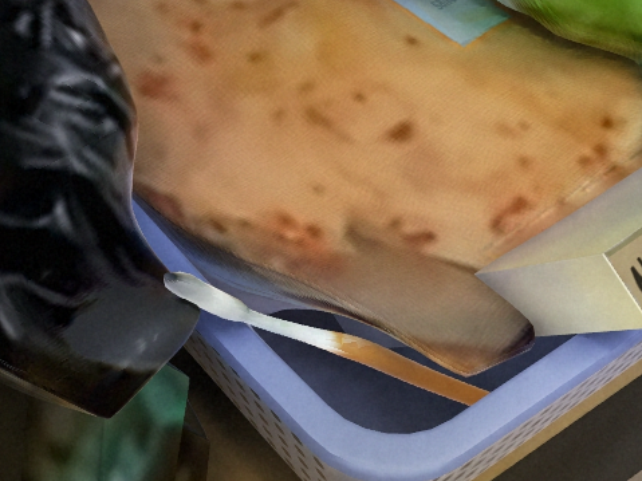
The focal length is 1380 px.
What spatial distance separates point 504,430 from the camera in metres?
0.394

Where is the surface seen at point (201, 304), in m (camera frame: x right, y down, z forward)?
(-0.033, 0.018, 0.384)

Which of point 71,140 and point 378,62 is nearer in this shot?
point 71,140

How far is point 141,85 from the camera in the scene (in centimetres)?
47.5

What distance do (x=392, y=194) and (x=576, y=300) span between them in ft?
0.276

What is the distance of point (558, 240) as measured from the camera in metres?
0.428

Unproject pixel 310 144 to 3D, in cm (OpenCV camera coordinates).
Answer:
(-0.4, -3.3, 47.3)

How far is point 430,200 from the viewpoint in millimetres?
461

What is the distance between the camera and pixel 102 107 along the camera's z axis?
0.385 meters

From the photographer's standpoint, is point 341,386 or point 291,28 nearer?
point 291,28

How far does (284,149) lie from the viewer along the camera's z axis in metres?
0.471

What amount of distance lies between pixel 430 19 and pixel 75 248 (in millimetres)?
188

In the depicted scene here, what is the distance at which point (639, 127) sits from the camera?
48.6 cm

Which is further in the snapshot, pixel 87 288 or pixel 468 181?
pixel 468 181

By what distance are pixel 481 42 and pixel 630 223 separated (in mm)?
137

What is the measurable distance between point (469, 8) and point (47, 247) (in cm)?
22.3

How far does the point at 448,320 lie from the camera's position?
0.428 metres
